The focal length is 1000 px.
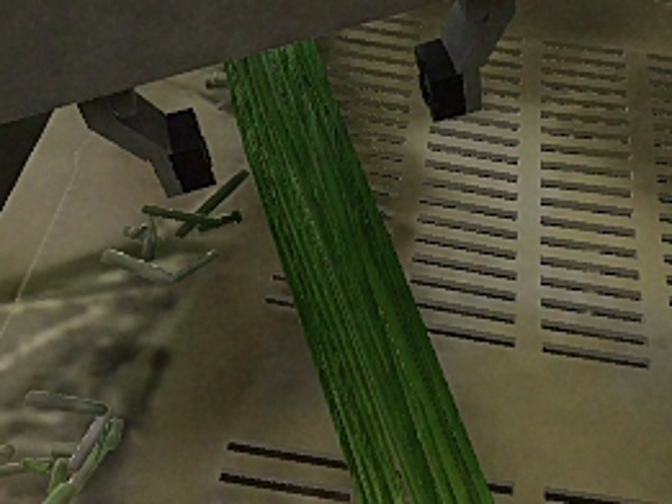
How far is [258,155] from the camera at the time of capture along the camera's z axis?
0.347 metres

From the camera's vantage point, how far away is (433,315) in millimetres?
339

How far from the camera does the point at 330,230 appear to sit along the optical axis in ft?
1.028

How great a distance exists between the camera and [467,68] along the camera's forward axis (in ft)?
0.917

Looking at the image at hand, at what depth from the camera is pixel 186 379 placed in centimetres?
31.0

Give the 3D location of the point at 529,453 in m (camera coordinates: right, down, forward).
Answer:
(0.060, 0.063, 0.303)

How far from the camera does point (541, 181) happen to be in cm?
39.8

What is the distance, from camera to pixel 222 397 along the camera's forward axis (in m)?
0.307

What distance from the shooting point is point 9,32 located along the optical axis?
23.3 centimetres

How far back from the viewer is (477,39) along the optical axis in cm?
27.2

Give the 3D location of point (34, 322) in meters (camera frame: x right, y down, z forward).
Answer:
(-0.095, 0.023, 0.322)

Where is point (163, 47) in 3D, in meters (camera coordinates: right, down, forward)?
(-0.041, -0.048, 0.244)
